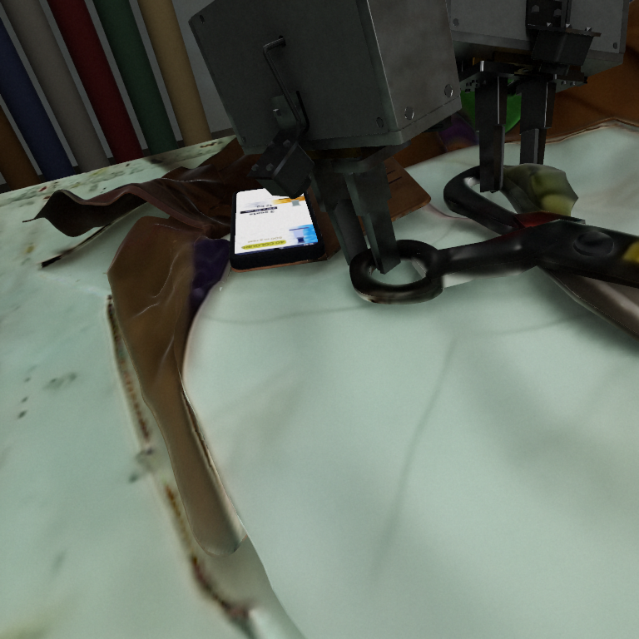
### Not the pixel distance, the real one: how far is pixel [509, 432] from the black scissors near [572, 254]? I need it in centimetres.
10.2 cm

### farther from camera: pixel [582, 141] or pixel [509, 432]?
pixel [582, 141]

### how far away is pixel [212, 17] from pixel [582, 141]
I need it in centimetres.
32.2 cm

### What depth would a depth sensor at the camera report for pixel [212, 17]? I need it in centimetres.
25.3 cm

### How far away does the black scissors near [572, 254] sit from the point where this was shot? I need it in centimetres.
24.2 cm

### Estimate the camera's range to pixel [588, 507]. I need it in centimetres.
18.4 cm

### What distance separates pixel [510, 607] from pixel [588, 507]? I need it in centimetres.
5.0 cm

